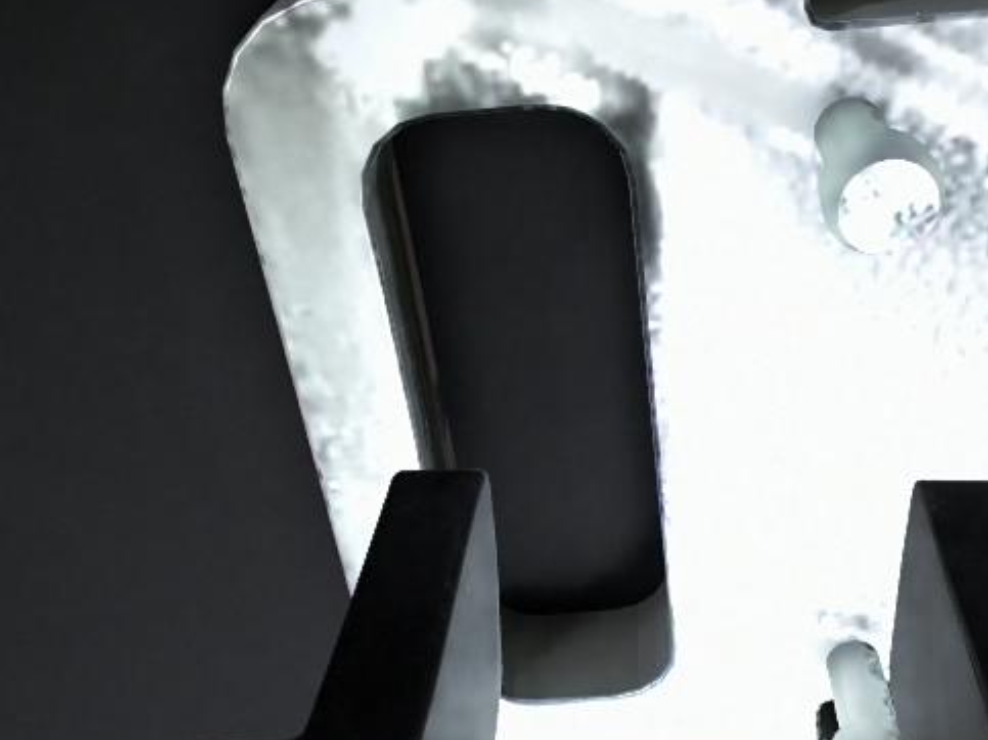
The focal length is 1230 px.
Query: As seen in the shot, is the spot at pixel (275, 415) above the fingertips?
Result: Yes.
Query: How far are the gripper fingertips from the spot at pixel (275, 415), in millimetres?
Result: Approximately 96 mm.
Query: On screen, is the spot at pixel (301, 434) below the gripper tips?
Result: No.
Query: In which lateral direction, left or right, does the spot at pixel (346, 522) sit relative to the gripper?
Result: Left.
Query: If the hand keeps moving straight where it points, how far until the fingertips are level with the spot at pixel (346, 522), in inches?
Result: Approximately 2.0 in.
